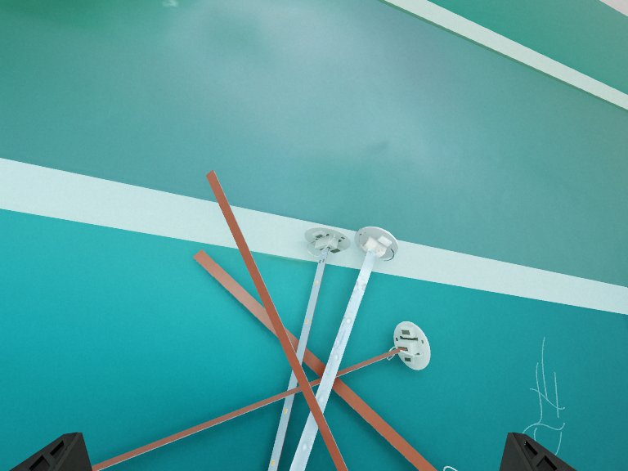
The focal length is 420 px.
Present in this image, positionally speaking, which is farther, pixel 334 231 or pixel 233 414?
pixel 334 231

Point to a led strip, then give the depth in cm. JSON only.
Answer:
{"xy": [309, 399], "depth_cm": 28.8}

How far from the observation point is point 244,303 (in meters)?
0.333

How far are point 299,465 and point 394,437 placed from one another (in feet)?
0.292

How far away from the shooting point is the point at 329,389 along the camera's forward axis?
30.9 centimetres

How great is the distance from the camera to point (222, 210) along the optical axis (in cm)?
29.1

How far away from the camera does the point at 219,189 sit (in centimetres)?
28.7

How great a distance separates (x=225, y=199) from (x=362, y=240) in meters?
0.156

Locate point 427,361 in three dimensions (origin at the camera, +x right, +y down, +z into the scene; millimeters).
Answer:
(94, 104, 348)

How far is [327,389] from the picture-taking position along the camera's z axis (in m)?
0.308

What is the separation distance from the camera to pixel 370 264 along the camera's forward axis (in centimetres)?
37.7

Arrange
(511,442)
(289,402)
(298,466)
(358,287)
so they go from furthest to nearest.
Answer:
1. (358,287)
2. (289,402)
3. (298,466)
4. (511,442)

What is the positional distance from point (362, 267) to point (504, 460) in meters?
0.265

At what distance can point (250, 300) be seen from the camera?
0.335m

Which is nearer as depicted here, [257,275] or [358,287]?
[257,275]

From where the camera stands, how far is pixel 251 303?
1.097ft

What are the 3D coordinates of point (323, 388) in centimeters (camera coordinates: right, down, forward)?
(0.7, 11.2, 30.8)

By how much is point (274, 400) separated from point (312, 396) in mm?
27
